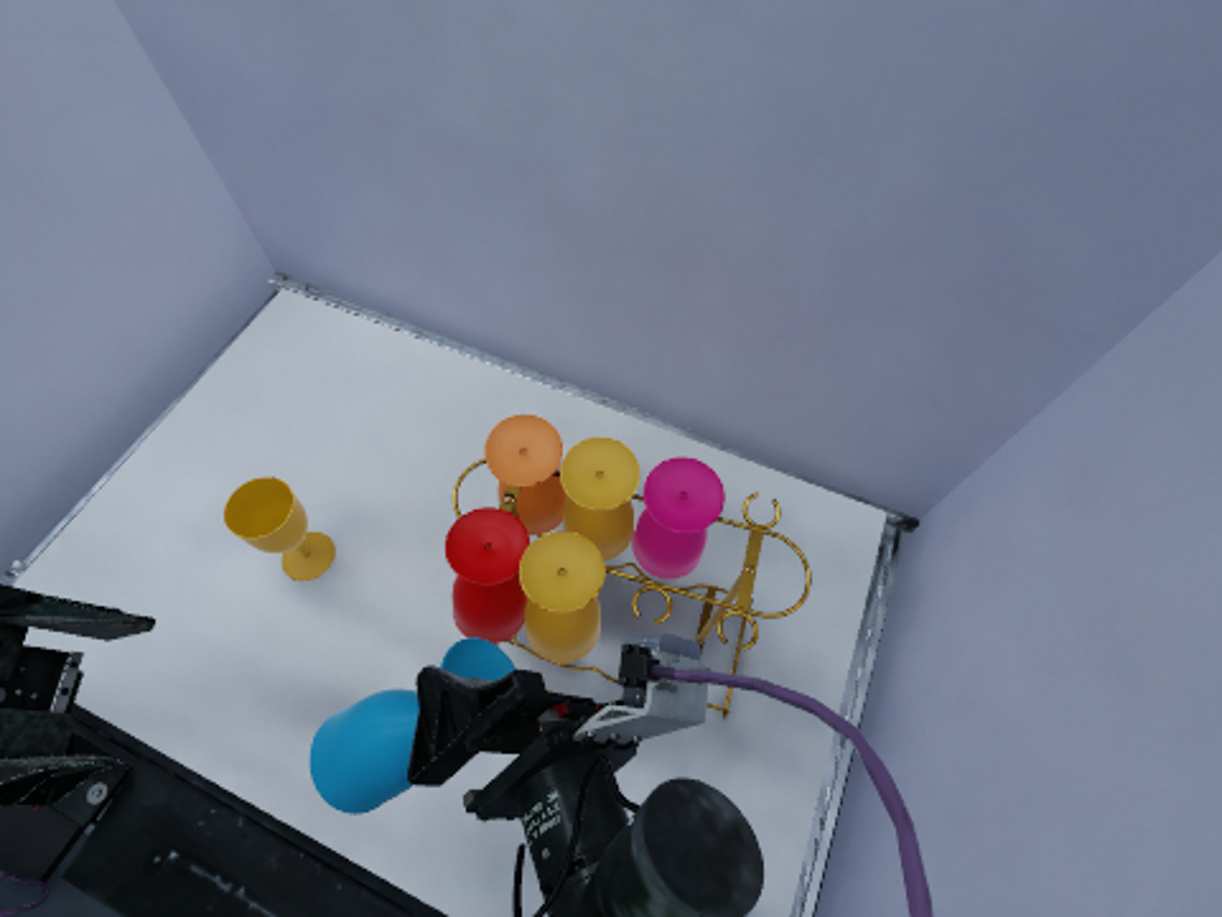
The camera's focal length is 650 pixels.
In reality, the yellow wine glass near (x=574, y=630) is 2.4 in wide.
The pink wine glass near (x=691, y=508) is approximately 2.4 in in width.
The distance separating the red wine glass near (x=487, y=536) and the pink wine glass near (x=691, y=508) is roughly 7.4 in.
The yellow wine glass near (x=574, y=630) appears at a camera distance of 24.9 in.
